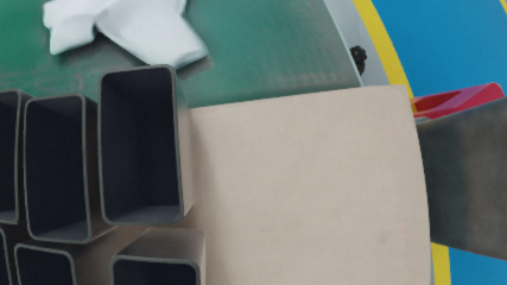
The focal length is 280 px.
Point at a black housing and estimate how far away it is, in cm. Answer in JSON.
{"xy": [151, 153], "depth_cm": 13.8}
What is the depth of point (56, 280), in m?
0.106
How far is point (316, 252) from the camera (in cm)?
13.1
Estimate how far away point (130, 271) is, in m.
0.092
